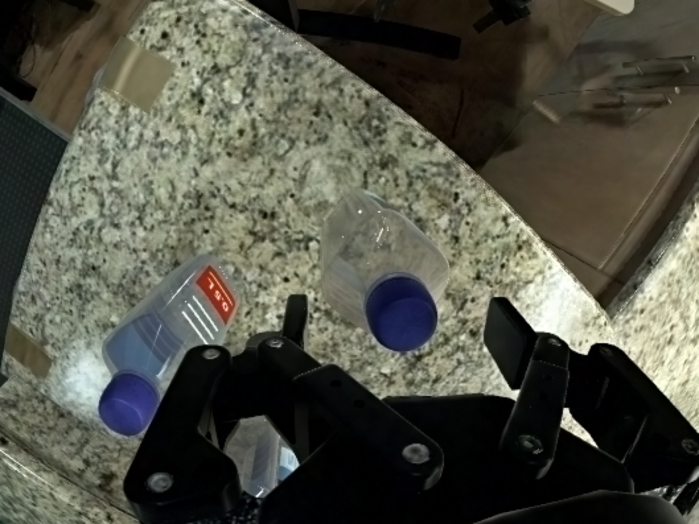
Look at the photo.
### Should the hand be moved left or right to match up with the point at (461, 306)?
right

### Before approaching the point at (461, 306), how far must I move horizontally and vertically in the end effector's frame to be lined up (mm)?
98 millimetres right / 83 millimetres down

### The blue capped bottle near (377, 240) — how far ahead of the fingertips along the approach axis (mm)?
approximately 32 millimetres

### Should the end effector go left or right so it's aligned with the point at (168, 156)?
left

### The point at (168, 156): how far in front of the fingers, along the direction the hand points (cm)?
approximately 17.1 centimetres

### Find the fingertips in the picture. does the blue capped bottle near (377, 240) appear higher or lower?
higher

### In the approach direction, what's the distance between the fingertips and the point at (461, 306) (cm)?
approximately 17.0 centimetres

